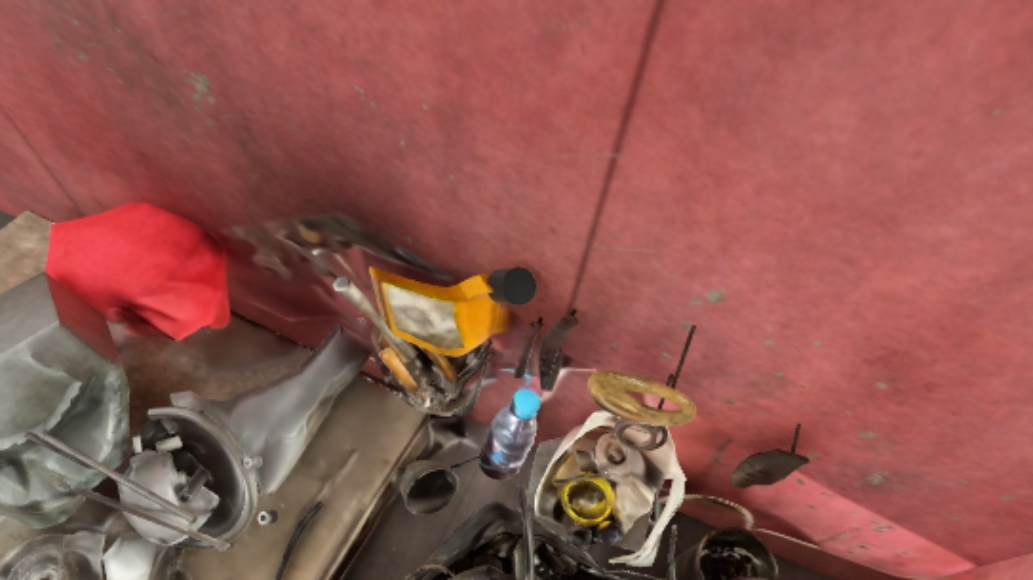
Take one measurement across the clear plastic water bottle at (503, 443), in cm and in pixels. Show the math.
Real size: about 4.7 cm
Edge pixels: (486, 435), (526, 455)
Size in the image = sqrt((526 - 486)^2 + (455 - 435)^2) = 45 px
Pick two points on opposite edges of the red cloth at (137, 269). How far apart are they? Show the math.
Real size: about 14.2 cm
Edge pixels: (137, 203), (137, 336)
Size in the image = 336 - 203 = 133 px
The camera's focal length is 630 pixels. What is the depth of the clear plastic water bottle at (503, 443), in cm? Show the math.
Distance from the camera = focal length * real size / size in the image = 630 * 4.7 / 45 = 65.8 cm
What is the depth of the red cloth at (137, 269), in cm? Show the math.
Distance from the camera = focal length * real size / size in the image = 630 * 14.2 / 133 = 67.3 cm
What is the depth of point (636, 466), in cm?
66.1
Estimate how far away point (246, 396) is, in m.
0.61
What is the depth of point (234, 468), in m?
0.55
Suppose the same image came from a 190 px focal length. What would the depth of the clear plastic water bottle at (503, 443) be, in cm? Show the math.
Distance from the camera = focal length * real size / size in the image = 190 * 4.7 / 45 = 19.8 cm
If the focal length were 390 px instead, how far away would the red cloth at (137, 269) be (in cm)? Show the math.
Distance from the camera = focal length * real size / size in the image = 390 * 14.2 / 133 = 41.6 cm
